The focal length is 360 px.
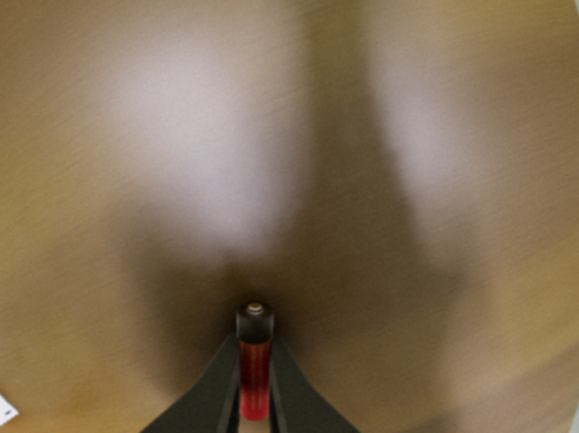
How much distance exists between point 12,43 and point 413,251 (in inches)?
5.19

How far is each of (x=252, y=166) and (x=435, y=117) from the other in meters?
0.05

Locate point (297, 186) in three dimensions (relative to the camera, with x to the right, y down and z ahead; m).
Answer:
(0.002, -0.008, 0.091)

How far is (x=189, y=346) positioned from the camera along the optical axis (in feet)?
0.35

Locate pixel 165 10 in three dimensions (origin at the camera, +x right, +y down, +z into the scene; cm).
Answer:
(-3.0, -5.1, 7.5)

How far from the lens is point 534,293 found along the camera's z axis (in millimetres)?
108

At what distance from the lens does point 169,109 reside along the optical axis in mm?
83

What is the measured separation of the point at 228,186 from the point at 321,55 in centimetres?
4.0

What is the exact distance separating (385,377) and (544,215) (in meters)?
0.08

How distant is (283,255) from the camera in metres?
0.10

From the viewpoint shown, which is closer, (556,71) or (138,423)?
(556,71)

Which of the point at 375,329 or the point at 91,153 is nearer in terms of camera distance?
the point at 91,153

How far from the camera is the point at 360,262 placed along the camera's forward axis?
0.326 feet

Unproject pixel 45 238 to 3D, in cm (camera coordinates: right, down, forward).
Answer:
(-7.4, 0.6, 9.1)

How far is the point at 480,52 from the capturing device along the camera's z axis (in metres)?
0.08

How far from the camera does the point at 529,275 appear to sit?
105mm

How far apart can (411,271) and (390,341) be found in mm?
26

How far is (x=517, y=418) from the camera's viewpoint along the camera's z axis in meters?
0.13

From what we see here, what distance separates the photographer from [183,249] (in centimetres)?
9.5

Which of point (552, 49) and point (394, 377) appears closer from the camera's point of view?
point (552, 49)

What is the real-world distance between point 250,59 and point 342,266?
60 millimetres
